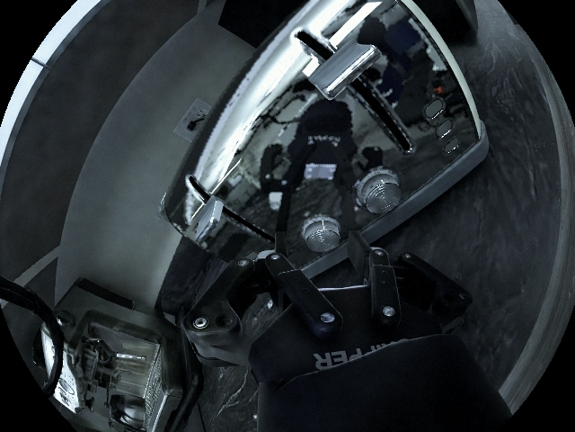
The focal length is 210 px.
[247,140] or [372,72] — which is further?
[247,140]

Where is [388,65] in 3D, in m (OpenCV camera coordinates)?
(0.054, -0.080, 0.080)

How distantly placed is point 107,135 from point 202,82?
0.294 meters

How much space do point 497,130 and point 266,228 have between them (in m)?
0.232

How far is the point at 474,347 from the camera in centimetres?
7.3

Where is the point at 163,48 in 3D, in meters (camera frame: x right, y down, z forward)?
(-0.343, -0.465, 0.367)

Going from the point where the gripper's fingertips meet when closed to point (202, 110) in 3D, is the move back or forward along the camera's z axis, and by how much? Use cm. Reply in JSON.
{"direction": "forward", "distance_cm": 29.1}

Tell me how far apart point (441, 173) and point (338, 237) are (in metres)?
0.095

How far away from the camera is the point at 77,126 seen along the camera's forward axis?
24.3 cm

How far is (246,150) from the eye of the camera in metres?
0.122

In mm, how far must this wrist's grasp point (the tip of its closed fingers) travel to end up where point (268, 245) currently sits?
41

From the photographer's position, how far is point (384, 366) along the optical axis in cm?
3.1

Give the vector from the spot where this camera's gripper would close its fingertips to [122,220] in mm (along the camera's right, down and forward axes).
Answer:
(-460, -7, 257)

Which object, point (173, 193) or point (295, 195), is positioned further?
point (173, 193)

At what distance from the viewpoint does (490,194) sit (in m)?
0.105

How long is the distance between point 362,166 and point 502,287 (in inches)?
5.07

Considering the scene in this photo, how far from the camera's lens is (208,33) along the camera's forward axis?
16.12 inches

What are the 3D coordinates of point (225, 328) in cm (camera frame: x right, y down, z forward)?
(-2.3, 4.2, 6.8)

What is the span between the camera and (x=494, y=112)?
11.1cm

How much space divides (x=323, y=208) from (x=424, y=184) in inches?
3.16

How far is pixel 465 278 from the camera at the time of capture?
0.101 m

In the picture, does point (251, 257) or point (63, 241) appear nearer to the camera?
point (251, 257)

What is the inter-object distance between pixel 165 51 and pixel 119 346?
0.772 meters

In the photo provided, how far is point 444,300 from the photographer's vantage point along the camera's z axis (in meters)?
0.074

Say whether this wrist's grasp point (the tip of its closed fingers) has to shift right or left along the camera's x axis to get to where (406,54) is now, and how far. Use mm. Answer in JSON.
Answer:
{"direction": "right", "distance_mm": 40}

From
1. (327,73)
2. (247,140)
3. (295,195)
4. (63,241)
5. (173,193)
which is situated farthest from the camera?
(63,241)

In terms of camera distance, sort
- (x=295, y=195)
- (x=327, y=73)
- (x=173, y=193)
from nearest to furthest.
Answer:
1. (x=327, y=73)
2. (x=295, y=195)
3. (x=173, y=193)
